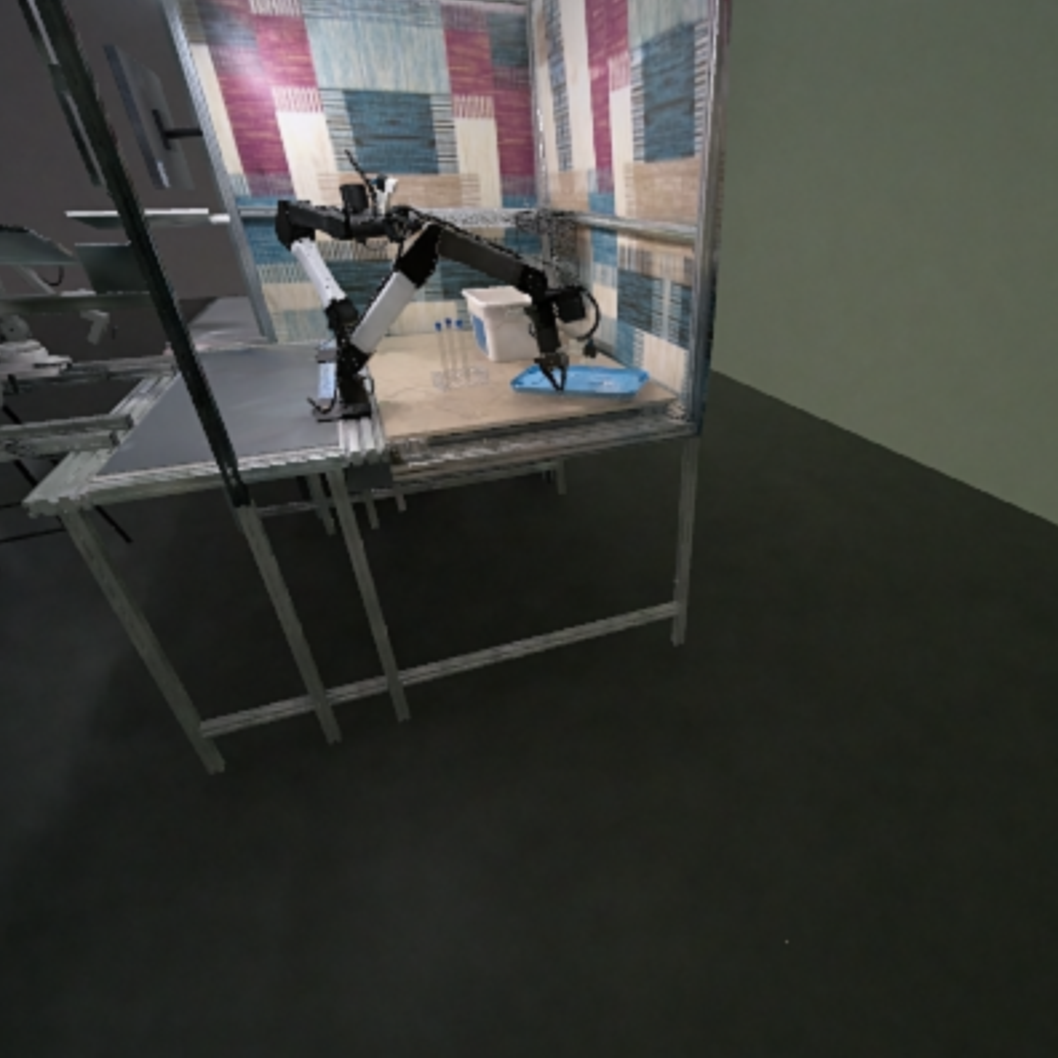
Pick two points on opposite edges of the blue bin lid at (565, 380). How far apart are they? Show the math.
True size ~ 34.8 cm
Endpoints: (515, 377), (643, 385)
Size in the image = sqrt((643 - 515)**2 + (385 - 377)**2) = 128 px
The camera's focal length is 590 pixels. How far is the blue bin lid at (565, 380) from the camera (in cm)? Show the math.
Distance = focal length * true size / size in the image = 590 * 34.8 / 128 = 160.4 cm
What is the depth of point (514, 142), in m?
2.05
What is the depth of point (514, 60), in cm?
193.7
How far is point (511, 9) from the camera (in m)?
1.87
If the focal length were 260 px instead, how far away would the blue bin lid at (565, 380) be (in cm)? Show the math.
Distance = focal length * true size / size in the image = 260 * 34.8 / 128 = 70.7 cm
